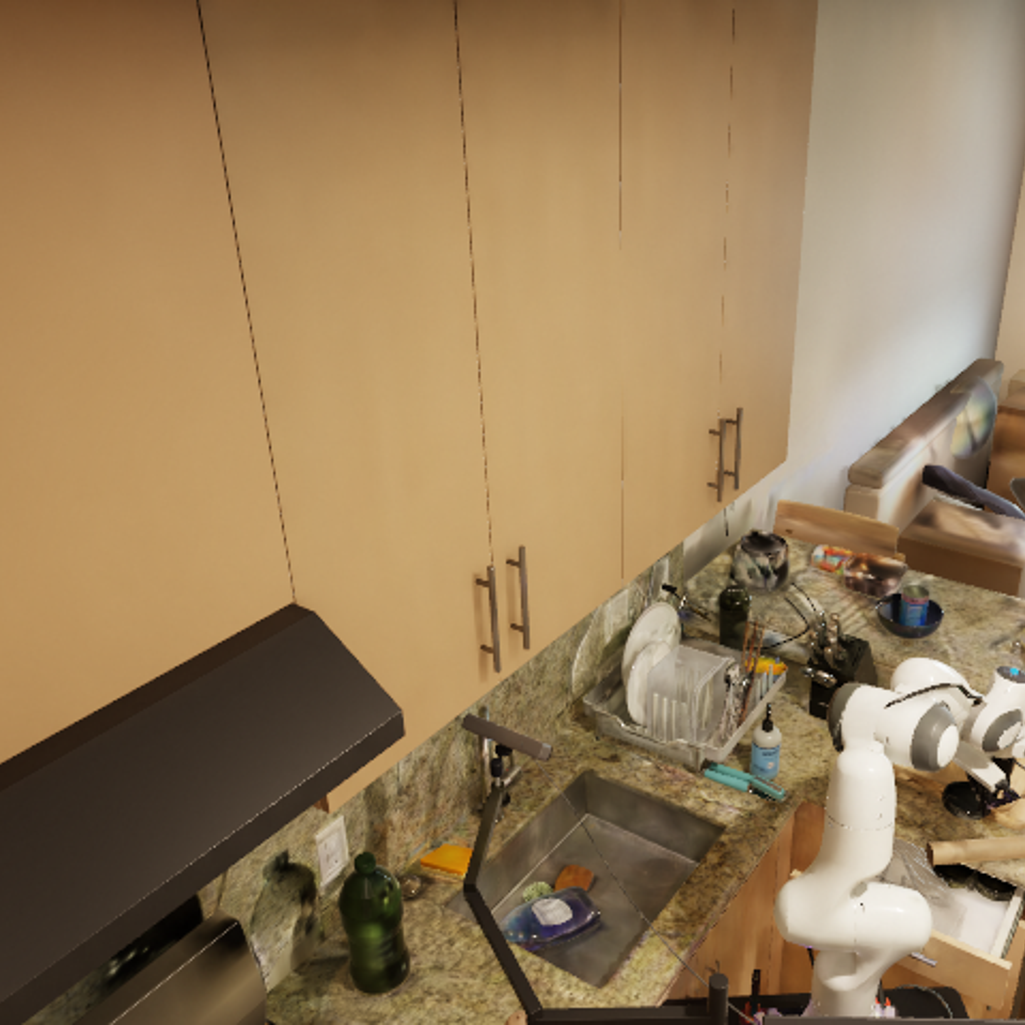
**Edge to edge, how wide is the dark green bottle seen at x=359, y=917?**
Close to 0.10 m.

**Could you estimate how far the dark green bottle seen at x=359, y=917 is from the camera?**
Roughly 1.86 m from the viewpoint.

